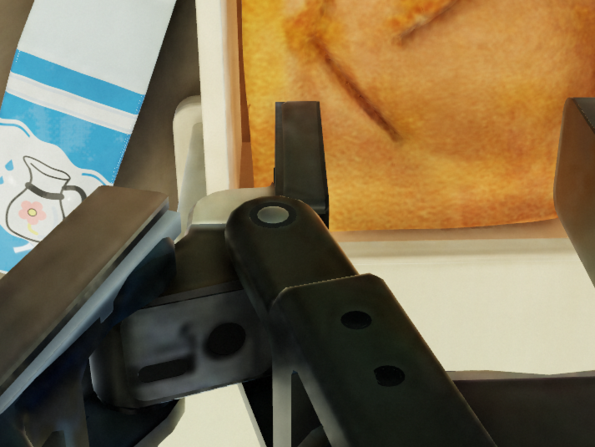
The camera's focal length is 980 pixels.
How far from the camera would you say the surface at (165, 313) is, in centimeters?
The camera is 11.8 cm from the surface at (165, 313).
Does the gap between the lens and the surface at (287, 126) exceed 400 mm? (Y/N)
N
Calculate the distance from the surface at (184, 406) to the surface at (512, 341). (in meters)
0.136 m
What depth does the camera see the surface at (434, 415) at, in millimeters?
Approximately 85 mm.
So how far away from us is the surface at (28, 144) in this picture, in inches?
It's 11.6 in away.
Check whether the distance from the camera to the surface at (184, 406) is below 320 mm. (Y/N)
Y
